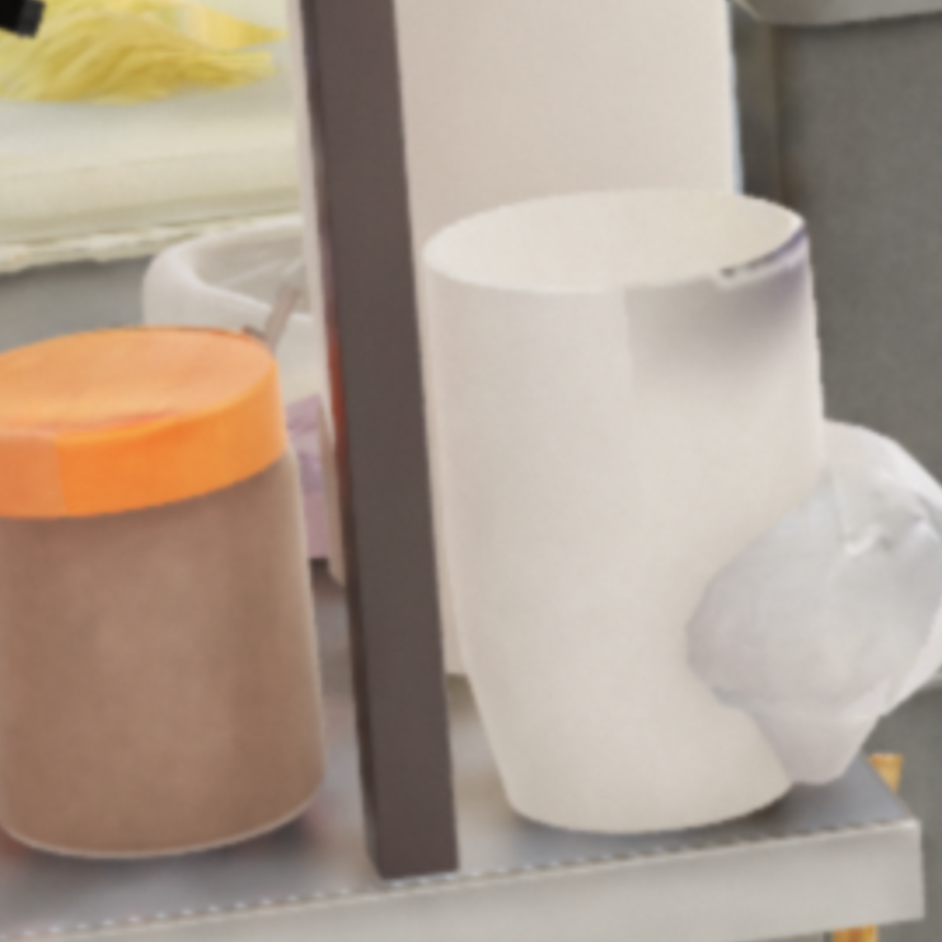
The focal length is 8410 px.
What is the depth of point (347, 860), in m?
2.836
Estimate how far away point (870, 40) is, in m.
3.641
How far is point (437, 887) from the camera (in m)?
2.807
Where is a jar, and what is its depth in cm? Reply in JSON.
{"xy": [172, 573], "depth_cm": 282.0}
